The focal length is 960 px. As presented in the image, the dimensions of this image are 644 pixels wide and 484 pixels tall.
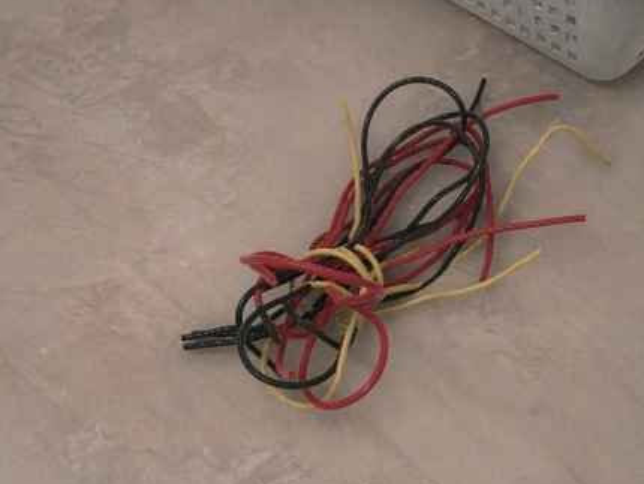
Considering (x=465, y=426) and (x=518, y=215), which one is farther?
(x=518, y=215)

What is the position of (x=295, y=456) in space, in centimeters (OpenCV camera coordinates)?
(-1.1, 9.2, 40.6)

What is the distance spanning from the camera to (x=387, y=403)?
1.371ft

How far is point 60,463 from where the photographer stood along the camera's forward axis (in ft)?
1.36

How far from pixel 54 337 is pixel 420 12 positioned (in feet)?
0.94

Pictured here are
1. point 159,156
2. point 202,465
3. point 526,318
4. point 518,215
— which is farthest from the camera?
point 159,156

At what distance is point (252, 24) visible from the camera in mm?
580

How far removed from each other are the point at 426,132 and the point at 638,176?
4.25 inches

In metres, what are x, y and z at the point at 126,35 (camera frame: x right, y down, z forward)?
(-0.119, -0.126, 0.585)

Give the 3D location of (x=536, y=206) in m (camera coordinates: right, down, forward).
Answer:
(0.106, -0.018, 0.478)

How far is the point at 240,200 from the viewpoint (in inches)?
19.56

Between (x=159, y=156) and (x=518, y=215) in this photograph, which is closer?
(x=518, y=215)

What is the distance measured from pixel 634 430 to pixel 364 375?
0.381 ft

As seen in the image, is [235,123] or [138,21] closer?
[235,123]

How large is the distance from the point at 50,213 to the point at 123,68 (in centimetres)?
11.2

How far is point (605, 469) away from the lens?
391mm

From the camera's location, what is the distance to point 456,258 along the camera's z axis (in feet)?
1.51

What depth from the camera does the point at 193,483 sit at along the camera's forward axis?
403mm

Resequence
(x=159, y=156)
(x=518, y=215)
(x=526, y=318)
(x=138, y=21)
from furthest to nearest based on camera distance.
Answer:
(x=138, y=21)
(x=159, y=156)
(x=518, y=215)
(x=526, y=318)

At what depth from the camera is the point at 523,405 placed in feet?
1.35

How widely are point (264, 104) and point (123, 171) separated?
3.43 inches

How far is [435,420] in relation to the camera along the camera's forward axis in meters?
0.41

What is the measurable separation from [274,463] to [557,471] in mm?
118
